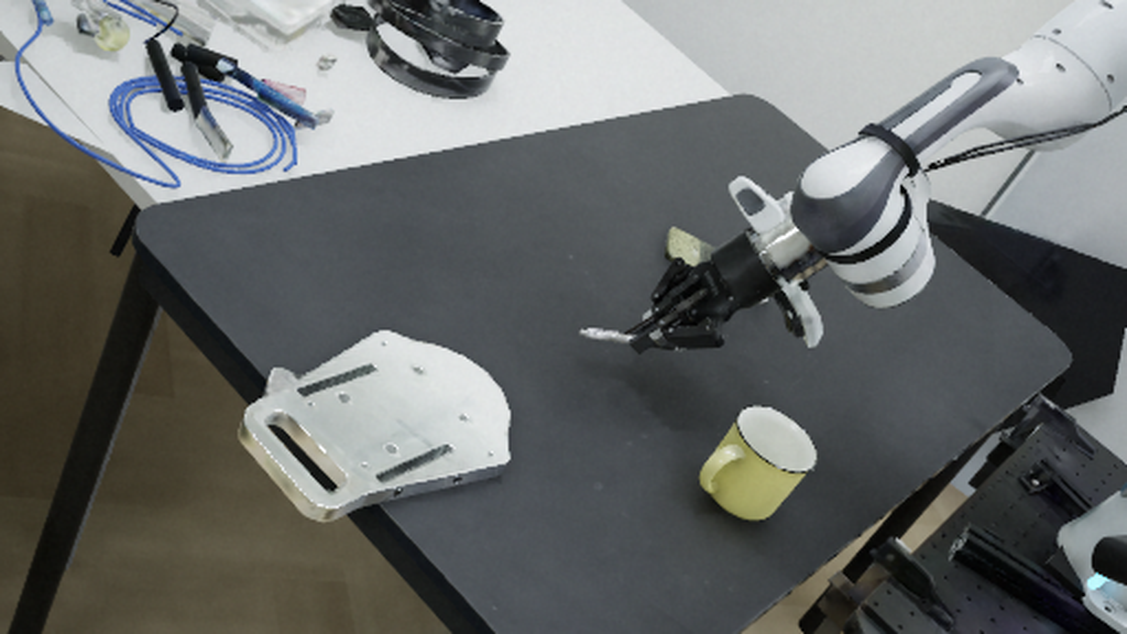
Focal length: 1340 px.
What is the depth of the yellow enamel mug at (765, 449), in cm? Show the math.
Real span ≈ 12.2 cm
Opposite edges: (718, 503), (793, 420)
Span in the image = sqrt((793 - 718)^2 + (503 - 420)^2) = 112 px
Distance from the camera = focal length * real span / span in the image = 1340 * 12.2 / 112 = 146.0 cm
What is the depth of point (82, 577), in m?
1.88
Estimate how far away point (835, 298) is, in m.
1.87
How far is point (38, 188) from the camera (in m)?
2.46
